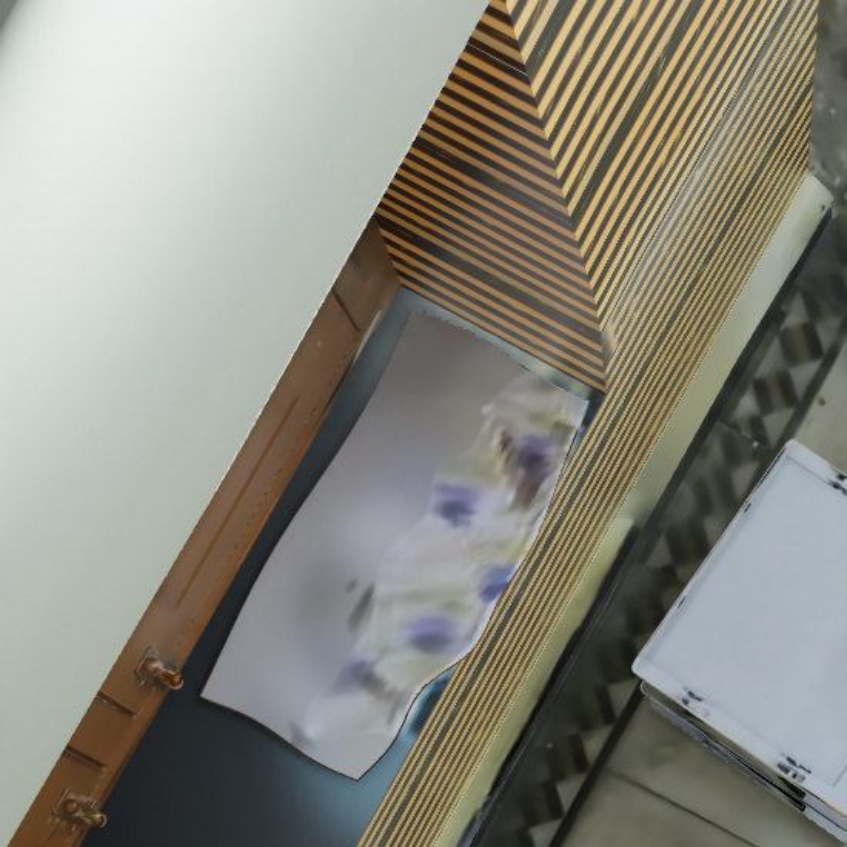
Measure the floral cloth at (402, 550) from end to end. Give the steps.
Physical size ≈ 38.3 cm
Edges: (289, 745), (514, 359)
Apparent size = √((514 - 289)² + (745 - 359)²) = 447 px
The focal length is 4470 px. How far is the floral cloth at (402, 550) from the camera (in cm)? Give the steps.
Depth = focal length · physical size / apparent size = 4470 · 38.3 / 447 = 383.0 cm
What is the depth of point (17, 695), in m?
2.352
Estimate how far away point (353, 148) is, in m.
2.448
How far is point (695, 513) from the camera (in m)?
4.561
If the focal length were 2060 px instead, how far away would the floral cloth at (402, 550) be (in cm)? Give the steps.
Depth = focal length · physical size / apparent size = 2060 · 38.3 / 447 = 176.5 cm
